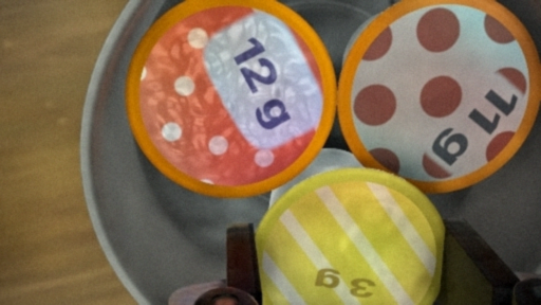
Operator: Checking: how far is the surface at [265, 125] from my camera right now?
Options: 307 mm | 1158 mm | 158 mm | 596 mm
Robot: 158 mm
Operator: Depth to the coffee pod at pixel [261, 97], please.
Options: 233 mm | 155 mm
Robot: 155 mm
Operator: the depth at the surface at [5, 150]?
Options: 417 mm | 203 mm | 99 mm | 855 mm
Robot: 203 mm
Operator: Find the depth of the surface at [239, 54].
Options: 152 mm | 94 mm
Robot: 152 mm
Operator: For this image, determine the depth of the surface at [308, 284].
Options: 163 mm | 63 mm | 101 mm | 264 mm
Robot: 163 mm
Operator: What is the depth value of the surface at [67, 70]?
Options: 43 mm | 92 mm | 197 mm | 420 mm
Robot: 197 mm
